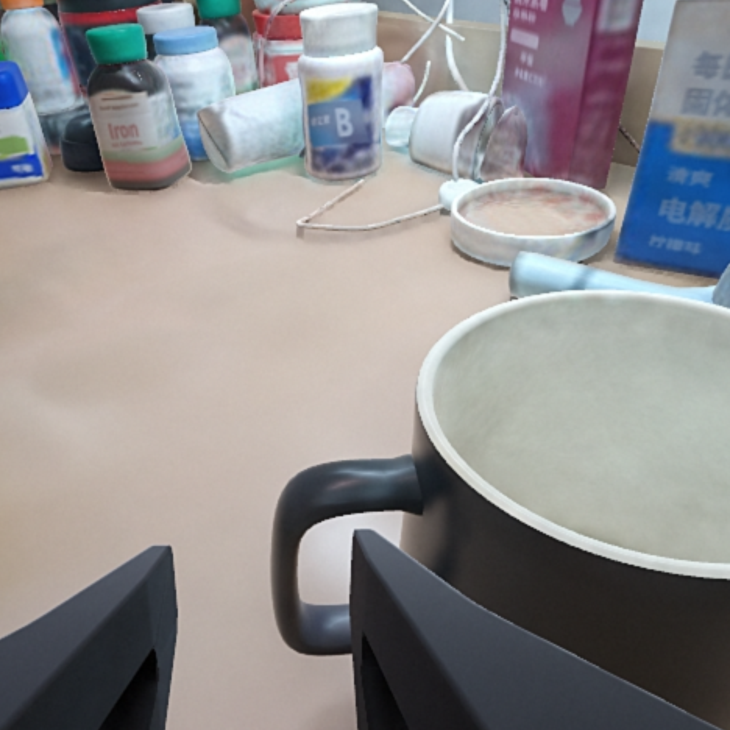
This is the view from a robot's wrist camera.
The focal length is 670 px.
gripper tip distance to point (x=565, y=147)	0.444 meters
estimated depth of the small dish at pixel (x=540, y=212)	0.420 meters
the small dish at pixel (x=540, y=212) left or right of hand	right
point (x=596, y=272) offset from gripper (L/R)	0.156 meters to the right
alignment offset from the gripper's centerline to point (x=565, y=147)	0.187 meters to the right, 0.043 meters up
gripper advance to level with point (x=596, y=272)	0.255 meters
